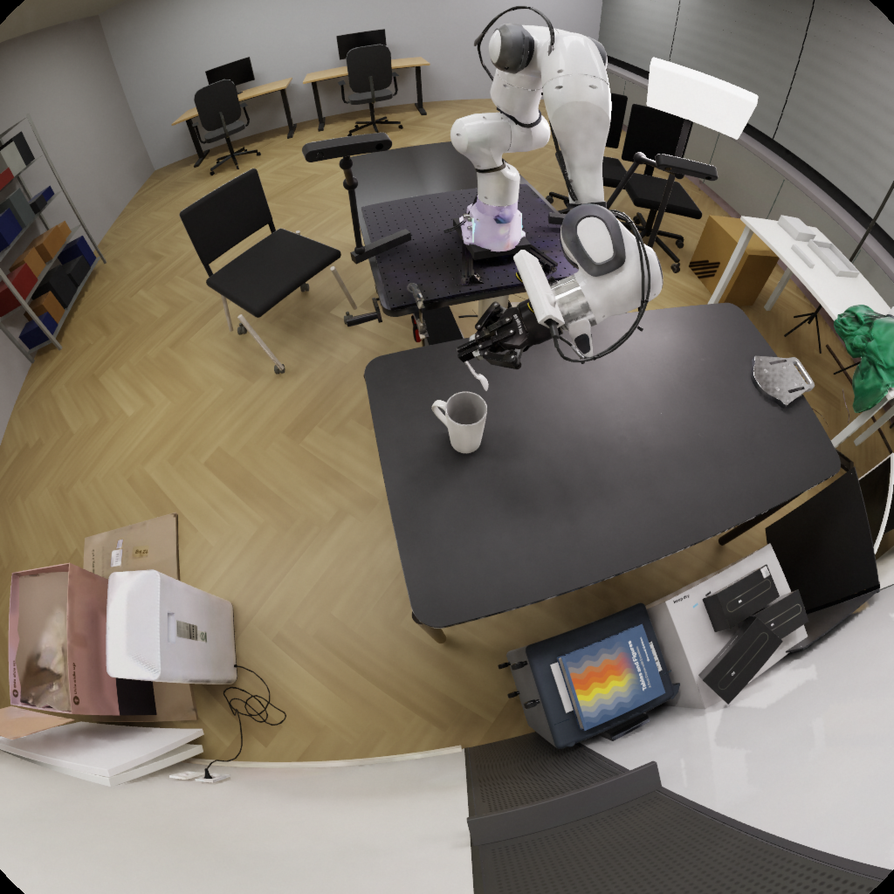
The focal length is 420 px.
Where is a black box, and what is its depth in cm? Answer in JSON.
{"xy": [721, 679], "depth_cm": 75.1}
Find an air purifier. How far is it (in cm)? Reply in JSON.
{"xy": [202, 640], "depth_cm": 117.4}
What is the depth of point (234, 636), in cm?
141.2
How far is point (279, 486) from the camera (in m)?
1.737
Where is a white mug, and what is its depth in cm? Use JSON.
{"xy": [466, 405], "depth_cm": 90.1}
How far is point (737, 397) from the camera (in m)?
1.003
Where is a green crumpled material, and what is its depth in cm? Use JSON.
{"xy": [863, 339], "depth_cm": 110.8}
